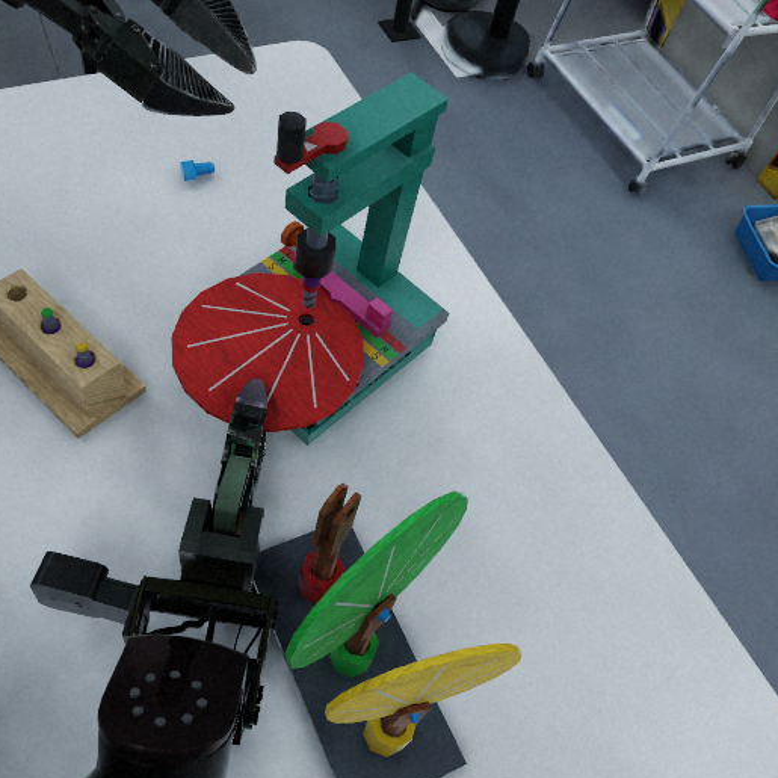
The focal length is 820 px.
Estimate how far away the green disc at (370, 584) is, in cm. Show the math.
Real size ≈ 14.6 cm
Opposite edges: (289, 666), (462, 492)
Size in the image = sqrt((462 - 289)^2 + (666 - 492)^2) = 245 px
Depth = focal length * real size / size in the image = 820 * 14.6 / 245 = 48.9 cm
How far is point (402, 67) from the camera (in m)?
2.391
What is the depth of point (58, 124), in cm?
93.5
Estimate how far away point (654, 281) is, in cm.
208.1
